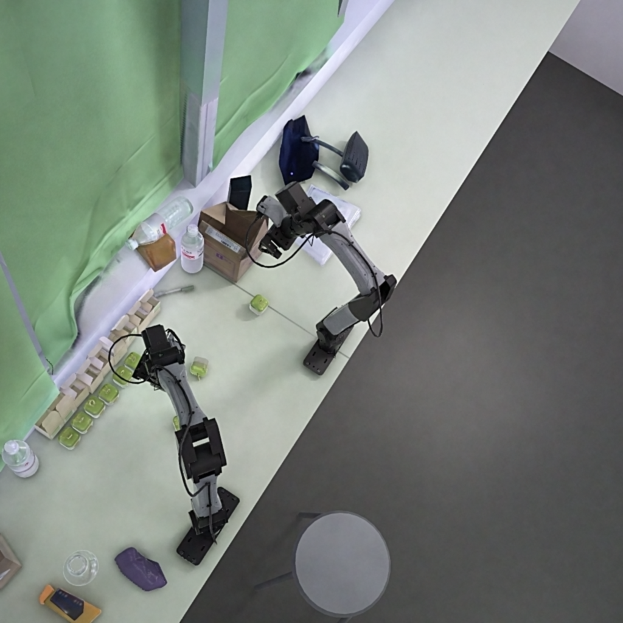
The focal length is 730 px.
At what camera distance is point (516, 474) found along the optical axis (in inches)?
114.26

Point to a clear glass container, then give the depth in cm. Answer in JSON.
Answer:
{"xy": [83, 573], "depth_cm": 173.4}

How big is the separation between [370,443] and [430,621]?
2.206 feet

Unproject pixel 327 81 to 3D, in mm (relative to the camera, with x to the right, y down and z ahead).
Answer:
(57, -818, 2584)

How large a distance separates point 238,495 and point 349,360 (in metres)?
1.126

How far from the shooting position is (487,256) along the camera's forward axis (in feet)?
10.845

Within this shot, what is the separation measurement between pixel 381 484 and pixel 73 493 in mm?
1287

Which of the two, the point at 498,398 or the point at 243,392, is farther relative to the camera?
the point at 498,398

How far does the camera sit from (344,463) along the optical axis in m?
2.791

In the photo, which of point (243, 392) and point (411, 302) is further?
point (411, 302)

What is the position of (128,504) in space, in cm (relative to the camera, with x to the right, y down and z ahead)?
(-47.4, 49.9, 188.1)

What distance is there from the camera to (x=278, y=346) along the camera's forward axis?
84.12 inches

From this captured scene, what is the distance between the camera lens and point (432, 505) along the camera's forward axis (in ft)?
9.144

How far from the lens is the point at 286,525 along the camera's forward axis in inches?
104.59

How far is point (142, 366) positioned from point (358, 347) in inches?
52.28

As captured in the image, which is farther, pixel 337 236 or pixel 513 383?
pixel 513 383

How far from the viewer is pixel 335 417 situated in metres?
2.860

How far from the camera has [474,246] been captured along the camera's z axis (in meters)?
3.315
